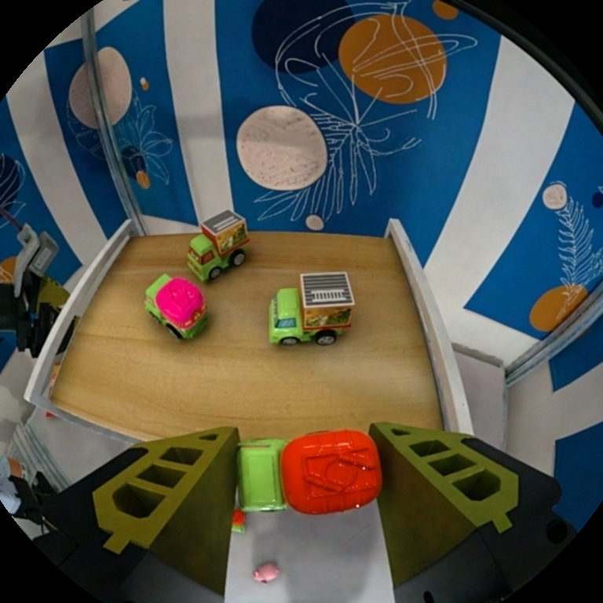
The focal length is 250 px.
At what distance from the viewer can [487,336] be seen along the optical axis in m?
0.50

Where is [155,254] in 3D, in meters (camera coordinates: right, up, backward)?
(-0.142, 0.045, -0.211)

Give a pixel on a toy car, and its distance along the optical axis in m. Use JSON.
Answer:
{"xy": [263, 477], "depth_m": 0.059}

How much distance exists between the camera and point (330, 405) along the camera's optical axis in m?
0.14

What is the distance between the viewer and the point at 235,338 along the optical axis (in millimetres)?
160

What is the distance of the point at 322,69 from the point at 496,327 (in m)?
0.63

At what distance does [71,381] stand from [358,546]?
49.3 centimetres

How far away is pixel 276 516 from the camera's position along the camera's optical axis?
323 millimetres

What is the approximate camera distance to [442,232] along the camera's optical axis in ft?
1.24

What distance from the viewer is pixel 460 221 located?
0.35 metres

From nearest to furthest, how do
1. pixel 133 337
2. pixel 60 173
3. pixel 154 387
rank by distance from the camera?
pixel 154 387
pixel 133 337
pixel 60 173

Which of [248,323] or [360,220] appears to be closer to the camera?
[248,323]

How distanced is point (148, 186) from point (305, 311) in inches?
27.69

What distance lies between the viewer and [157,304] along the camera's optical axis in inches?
5.30

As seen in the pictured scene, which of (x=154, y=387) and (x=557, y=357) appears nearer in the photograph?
(x=154, y=387)

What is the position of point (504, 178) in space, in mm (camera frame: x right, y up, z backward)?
(309, 187, -256)

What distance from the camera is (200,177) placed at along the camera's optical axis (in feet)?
1.60

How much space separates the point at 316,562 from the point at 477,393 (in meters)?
0.51
